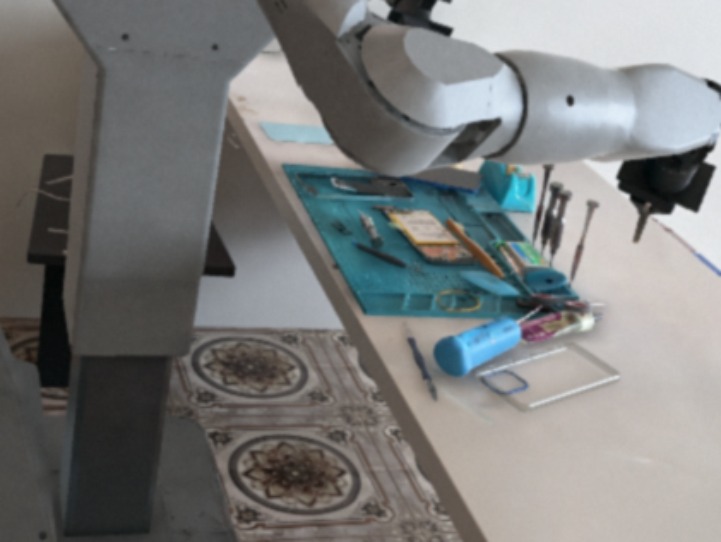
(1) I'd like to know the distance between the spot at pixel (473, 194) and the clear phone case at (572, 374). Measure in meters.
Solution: 0.50 m
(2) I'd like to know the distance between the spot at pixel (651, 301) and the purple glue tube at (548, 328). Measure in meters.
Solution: 0.23 m
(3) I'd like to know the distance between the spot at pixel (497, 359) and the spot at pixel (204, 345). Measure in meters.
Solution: 1.53 m
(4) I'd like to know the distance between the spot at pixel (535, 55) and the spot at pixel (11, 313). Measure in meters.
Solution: 1.92 m
